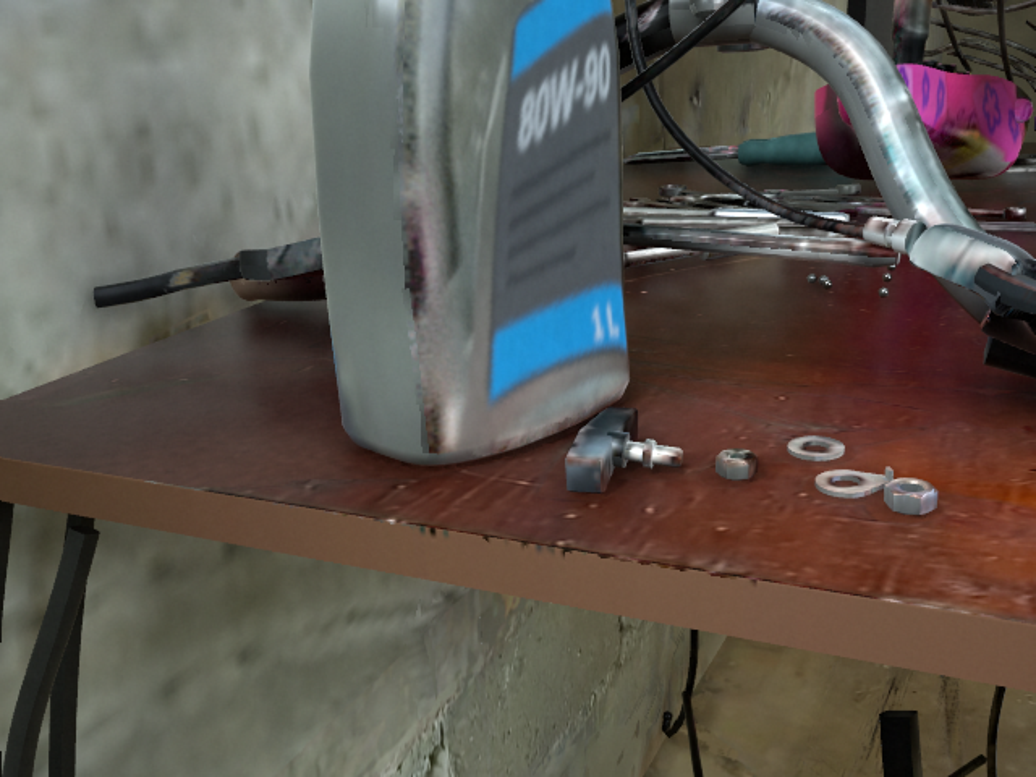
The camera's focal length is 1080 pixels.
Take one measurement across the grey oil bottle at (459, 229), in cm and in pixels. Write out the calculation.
Real span ~ 10.5 cm
Endpoints: (320, 234), (623, 225)
Span in the image = sqrt((623 - 320)**2 + (234 - 225)**2) = 303 px
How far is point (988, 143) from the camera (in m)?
0.731
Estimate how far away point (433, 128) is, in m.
0.310
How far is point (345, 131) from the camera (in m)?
0.320
